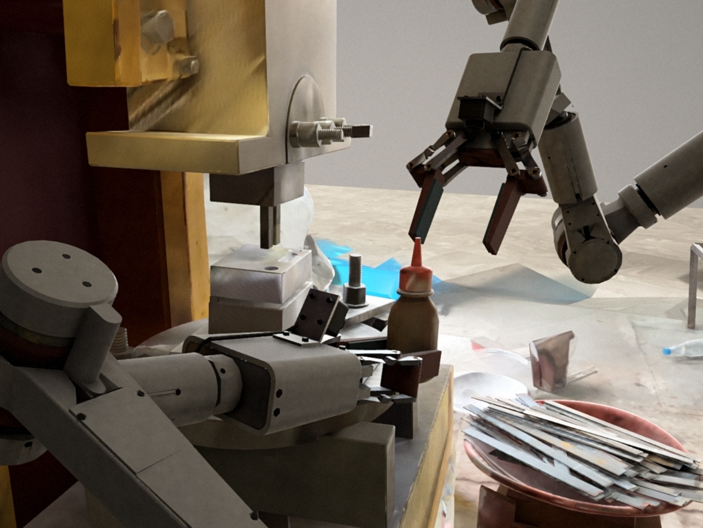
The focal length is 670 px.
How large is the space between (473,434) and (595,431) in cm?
20.7

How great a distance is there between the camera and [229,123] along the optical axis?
1.643ft

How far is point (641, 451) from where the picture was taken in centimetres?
111.5

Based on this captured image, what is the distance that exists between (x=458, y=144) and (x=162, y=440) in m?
0.421

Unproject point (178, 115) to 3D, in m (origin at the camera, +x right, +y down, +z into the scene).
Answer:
(-0.131, -0.112, 0.509)

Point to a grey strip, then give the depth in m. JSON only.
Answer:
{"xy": [641, 446], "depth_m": 1.110}

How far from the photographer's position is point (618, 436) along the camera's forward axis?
114.9 centimetres

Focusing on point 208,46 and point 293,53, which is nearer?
point 208,46

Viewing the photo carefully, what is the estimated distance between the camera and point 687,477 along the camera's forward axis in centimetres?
105.0

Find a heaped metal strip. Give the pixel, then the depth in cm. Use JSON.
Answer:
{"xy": [559, 461], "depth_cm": 106.6}

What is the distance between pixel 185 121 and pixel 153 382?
0.233 m

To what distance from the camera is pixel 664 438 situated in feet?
3.893

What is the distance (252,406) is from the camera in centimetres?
39.0

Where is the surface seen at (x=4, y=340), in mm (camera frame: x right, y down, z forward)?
(-138, 30, 268)

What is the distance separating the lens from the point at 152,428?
0.900 feet

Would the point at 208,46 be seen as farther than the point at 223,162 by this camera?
Yes

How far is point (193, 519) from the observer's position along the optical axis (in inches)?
9.70

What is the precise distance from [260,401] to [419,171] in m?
0.310

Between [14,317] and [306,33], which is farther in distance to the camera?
[306,33]
